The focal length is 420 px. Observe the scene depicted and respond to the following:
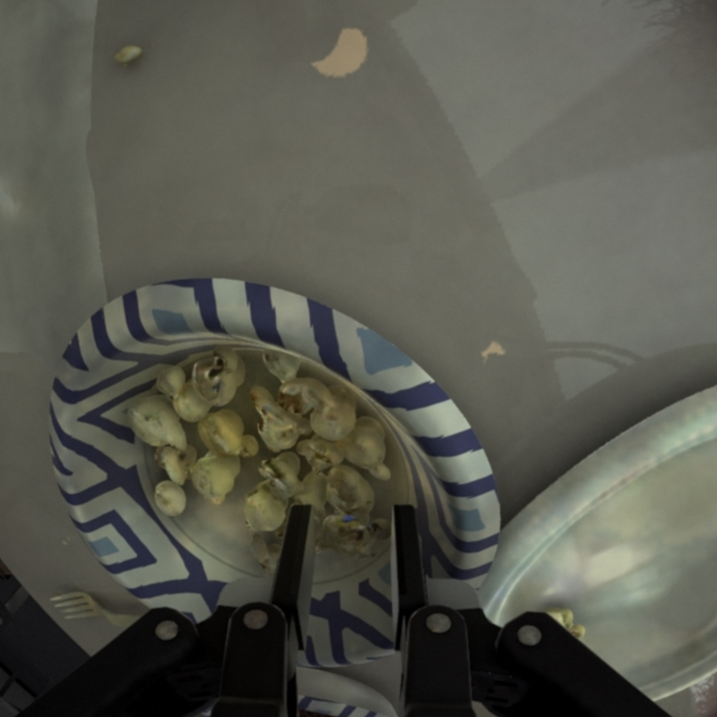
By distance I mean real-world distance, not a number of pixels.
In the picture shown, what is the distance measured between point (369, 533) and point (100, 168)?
0.504ft

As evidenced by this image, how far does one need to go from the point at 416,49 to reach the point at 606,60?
0.185 ft

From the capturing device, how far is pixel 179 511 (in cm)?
13.9

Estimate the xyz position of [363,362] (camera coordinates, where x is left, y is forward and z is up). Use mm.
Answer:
(-1, 88, -1)

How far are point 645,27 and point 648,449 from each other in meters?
0.13

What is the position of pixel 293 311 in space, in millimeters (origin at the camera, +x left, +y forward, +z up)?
(14, 87, 10)

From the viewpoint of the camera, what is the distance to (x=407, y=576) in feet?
0.28

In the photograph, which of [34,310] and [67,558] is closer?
[34,310]

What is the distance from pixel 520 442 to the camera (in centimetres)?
12.6

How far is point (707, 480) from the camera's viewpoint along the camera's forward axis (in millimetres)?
117

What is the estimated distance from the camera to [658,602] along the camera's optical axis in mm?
140

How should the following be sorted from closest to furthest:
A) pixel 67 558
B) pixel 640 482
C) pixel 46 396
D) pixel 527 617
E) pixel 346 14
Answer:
pixel 527 617 → pixel 346 14 → pixel 640 482 → pixel 46 396 → pixel 67 558

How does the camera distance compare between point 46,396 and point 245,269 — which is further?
point 46,396

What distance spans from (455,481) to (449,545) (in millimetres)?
26

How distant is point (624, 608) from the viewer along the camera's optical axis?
143mm

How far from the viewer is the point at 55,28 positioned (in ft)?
0.33

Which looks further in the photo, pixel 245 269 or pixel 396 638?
pixel 245 269

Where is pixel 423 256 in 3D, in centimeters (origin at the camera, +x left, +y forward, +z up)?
(-1.8, 11.3, 2.9)

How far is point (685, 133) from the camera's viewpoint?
3.38 inches

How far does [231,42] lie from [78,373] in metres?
0.11

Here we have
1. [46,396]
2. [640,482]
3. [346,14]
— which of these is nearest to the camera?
[346,14]

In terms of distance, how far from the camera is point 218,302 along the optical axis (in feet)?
0.29

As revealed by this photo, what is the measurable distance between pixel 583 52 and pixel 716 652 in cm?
30.3
